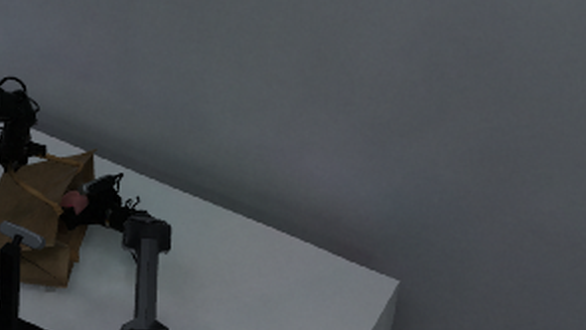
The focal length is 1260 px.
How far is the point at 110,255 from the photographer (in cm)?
286.6

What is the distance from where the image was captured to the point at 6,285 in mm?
2302

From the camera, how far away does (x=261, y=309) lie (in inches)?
110.43

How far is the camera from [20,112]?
8.395 feet

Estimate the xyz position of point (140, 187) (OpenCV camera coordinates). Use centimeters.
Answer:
(-37.7, 5.6, 308.8)

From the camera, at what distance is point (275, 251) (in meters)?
2.975

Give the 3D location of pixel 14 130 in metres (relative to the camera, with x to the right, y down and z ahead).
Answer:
(-0.579, -0.074, 2.590)

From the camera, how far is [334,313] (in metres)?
2.835

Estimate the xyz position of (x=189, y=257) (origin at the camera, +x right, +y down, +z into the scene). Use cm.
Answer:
(-23.9, 21.4, 290.7)

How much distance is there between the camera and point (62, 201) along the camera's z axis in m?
2.892

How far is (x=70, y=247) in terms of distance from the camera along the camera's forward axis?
2840 mm

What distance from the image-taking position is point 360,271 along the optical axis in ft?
9.737
